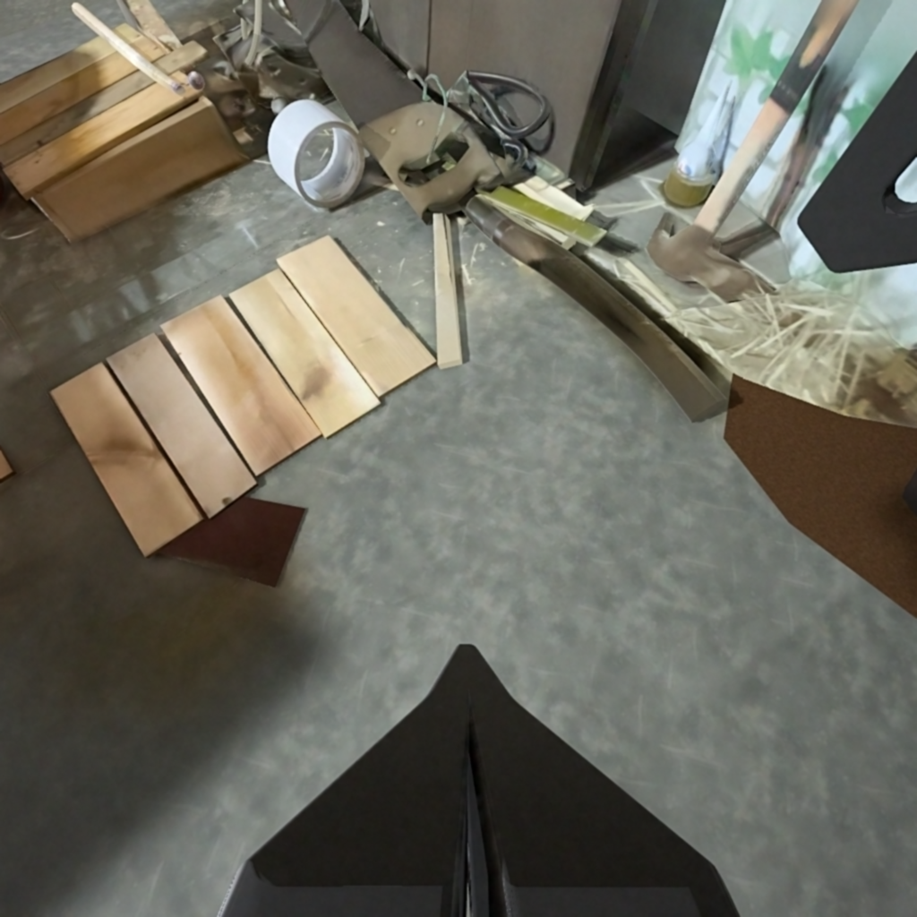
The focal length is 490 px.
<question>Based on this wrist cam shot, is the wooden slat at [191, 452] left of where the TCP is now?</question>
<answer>Yes</answer>
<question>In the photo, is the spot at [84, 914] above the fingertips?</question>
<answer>No</answer>
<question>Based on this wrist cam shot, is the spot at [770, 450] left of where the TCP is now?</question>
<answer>No</answer>
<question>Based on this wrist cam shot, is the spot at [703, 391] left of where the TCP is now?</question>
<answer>No</answer>
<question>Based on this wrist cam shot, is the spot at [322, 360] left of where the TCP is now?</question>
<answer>Yes</answer>
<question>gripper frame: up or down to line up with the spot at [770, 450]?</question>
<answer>Down</answer>
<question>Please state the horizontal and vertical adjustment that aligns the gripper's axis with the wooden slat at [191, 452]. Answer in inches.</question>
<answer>Left by 9.8in; down by 1.5in</answer>
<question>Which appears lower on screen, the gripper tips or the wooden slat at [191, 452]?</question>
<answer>The gripper tips</answer>
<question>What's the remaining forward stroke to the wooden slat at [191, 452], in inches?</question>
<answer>Approx. 13.4in</answer>
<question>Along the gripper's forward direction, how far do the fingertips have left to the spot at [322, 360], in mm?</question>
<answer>Approx. 407mm</answer>
